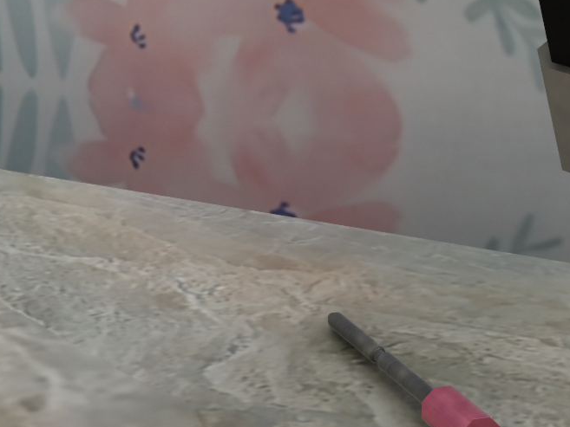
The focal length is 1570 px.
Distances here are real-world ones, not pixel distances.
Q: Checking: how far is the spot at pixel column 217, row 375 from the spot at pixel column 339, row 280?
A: 0.081 m
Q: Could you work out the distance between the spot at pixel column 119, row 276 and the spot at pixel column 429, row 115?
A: 0.166 m
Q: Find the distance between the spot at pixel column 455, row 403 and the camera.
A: 0.388 m
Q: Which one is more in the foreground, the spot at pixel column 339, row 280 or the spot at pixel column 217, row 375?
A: the spot at pixel column 217, row 375
